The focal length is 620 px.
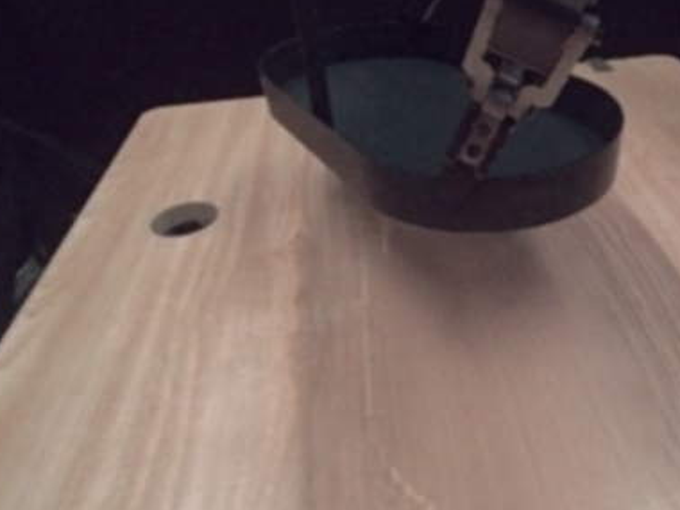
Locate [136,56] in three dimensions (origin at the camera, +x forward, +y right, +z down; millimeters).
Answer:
(1653, -492, -498)

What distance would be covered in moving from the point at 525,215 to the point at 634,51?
5.767 feet

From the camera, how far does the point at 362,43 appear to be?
523 mm

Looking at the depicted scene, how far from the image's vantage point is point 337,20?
1.55 meters

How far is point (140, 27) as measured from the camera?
62.68 inches

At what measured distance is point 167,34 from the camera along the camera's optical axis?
1583 mm

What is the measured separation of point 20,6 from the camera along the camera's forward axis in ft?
5.21

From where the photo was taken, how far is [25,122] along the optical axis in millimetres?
1771

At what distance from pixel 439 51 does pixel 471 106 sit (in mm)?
271

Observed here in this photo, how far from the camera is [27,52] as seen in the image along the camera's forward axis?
5.456 ft

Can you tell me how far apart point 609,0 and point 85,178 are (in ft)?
4.66

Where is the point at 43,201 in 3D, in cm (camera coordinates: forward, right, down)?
(153.4, -65.6, -12.3)

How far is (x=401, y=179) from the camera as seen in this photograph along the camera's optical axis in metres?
0.30

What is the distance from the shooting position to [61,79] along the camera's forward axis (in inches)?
66.20

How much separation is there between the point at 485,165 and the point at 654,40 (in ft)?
5.98

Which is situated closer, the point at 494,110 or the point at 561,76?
the point at 561,76

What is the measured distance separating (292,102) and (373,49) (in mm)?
165

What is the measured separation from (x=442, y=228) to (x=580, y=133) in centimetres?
13.2

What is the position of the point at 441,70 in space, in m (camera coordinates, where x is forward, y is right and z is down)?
(0.486, 0.082, -0.146)
